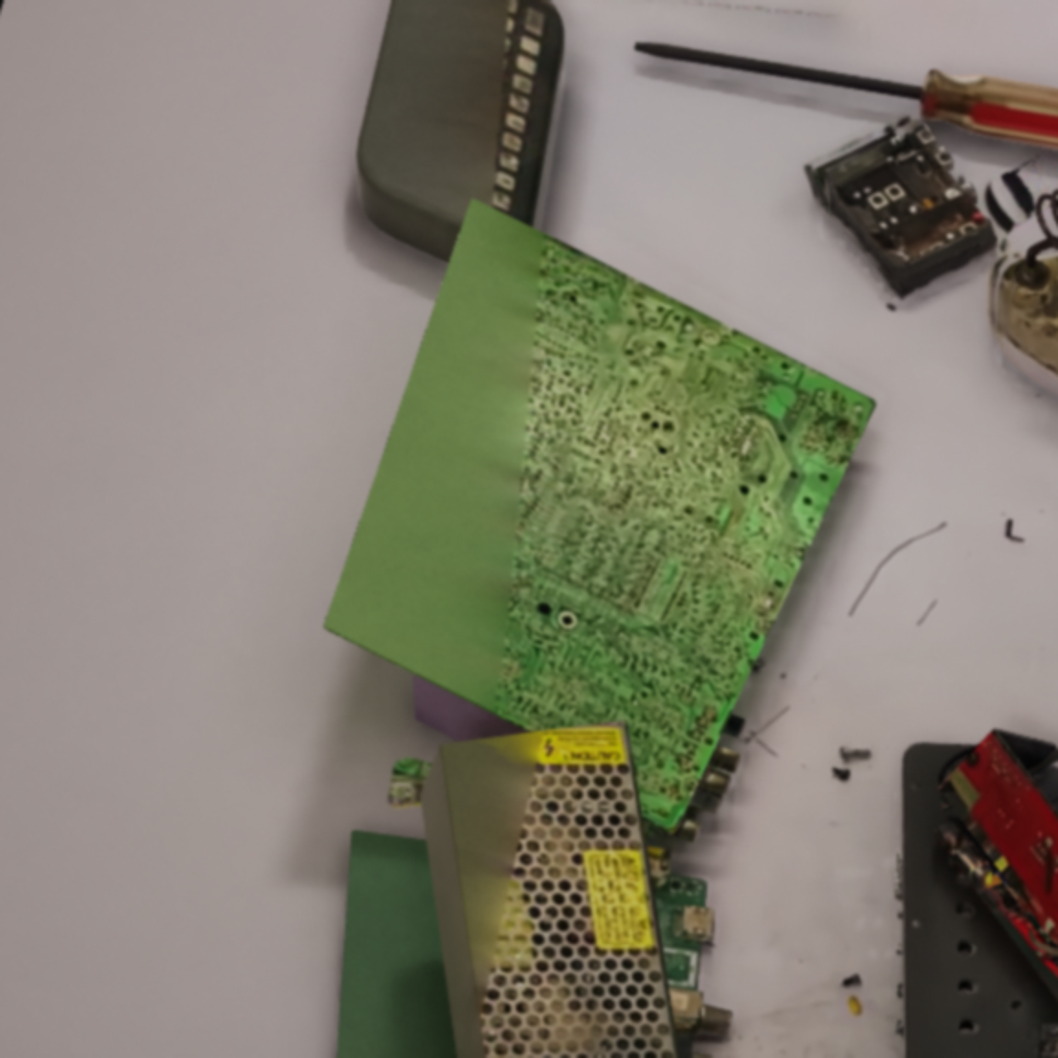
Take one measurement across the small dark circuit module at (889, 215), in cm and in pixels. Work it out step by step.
Actual size: about 5.0 cm
Opposite edges: (850, 237), (955, 181)
Size in the image = sqrt((955 - 850)^2 + (237 - 181)^2) = 119 px
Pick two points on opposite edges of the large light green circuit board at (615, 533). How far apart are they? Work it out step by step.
Actual size: about 16.9 cm
Opposite edges: (385, 446), (785, 598)
Size in the image = sqrt((785 - 385)^2 + (598 - 446)^2) = 428 px
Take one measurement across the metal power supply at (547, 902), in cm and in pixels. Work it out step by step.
Actual size: about 8.3 cm
Opposite edges: (437, 918), (653, 887)
Size in the image = sqrt((653 - 437)^2 + (918 - 887)^2) = 218 px
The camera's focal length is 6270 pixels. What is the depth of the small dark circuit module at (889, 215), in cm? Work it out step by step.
Distance = focal length * actual size / size in the image = 6270 * 5.0 / 119 = 263.4 cm
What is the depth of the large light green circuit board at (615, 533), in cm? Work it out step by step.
Distance = focal length * actual size / size in the image = 6270 * 16.9 / 428 = 247.6 cm
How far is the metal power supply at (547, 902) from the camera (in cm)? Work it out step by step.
Distance = focal length * actual size / size in the image = 6270 * 8.3 / 218 = 238.7 cm
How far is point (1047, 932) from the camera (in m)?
2.40
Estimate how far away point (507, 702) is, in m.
2.42
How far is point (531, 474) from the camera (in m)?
2.48
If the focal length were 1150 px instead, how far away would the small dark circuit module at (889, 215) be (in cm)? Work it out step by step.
Distance = focal length * actual size / size in the image = 1150 * 5.0 / 119 = 48.3 cm
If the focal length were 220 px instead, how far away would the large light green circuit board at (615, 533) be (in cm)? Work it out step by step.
Distance = focal length * actual size / size in the image = 220 * 16.9 / 428 = 8.7 cm
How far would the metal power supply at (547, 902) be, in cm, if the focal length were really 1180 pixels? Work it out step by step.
Distance = focal length * actual size / size in the image = 1180 * 8.3 / 218 = 44.9 cm
